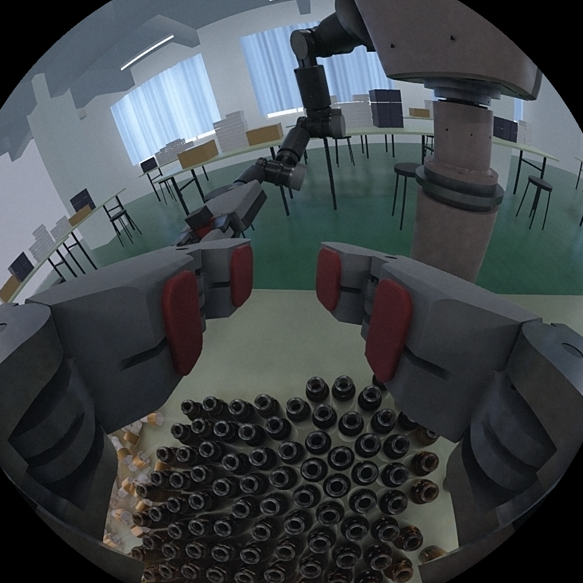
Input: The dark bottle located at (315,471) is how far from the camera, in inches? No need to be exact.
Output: 6 inches
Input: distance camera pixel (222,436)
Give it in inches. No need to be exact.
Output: 7 inches
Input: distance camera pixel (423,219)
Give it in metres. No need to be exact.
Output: 0.34 metres
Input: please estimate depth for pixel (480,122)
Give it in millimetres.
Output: 178 millimetres
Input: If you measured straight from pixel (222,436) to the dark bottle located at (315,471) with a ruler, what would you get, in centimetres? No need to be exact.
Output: 9 centimetres
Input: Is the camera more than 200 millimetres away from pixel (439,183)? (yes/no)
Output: yes
